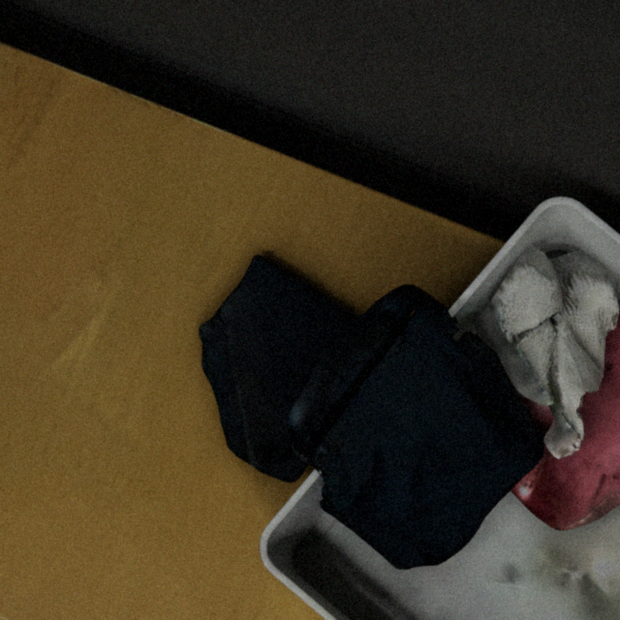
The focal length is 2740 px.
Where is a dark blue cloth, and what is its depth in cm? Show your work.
Location: (447, 409)
Endpoints: (227, 296), (500, 500)
Apparent span = √((500 - 227)² + (500 - 296)²) = 341 px
Physical span ≈ 29.3 cm
Distance = focal length · physical span / apparent span = 2740 · 29.3 / 341 = 235.4 cm
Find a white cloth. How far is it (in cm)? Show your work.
Location: (528, 334)
Endpoints: (474, 323), (604, 365)
Apparent span = √((604 - 474)² + (365 - 323)²) = 137 px
Physical span ≈ 11.2 cm
Distance = focal length · physical span / apparent span = 2740 · 11.2 / 137 = 224.0 cm
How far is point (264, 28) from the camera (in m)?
2.136
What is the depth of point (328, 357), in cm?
216.0
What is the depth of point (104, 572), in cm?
229.3
